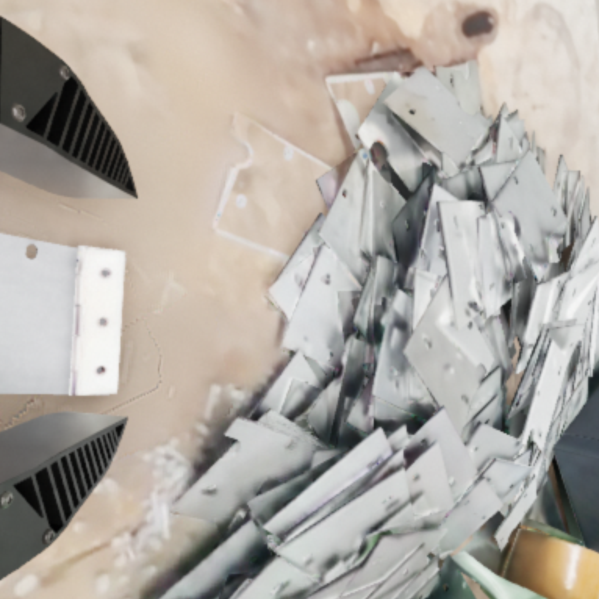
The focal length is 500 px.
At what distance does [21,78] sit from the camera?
0.114 m

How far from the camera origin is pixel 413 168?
11.86 inches

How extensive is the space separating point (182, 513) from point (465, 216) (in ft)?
0.699

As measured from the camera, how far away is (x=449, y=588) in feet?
1.005

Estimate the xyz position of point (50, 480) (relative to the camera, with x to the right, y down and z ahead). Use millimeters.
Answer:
(-64, 47, 128)

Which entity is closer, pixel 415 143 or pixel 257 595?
pixel 257 595

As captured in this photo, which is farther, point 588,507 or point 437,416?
point 588,507

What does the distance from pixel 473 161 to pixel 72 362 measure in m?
0.241

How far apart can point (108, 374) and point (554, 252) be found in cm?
26.6

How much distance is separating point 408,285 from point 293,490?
12.1 cm

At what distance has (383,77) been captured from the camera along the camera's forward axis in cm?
31.0

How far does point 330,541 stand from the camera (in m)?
0.226

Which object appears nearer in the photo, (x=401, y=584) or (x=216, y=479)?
(x=216, y=479)

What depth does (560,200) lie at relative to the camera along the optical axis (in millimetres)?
376

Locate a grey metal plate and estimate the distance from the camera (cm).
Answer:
(7,316), 18.1 cm

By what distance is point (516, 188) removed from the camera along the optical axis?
0.980ft

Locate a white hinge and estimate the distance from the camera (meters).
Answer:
[104, 297], 0.199 meters

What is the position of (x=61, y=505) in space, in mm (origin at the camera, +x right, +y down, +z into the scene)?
(-66, 58, 137)

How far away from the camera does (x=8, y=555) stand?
0.114 meters
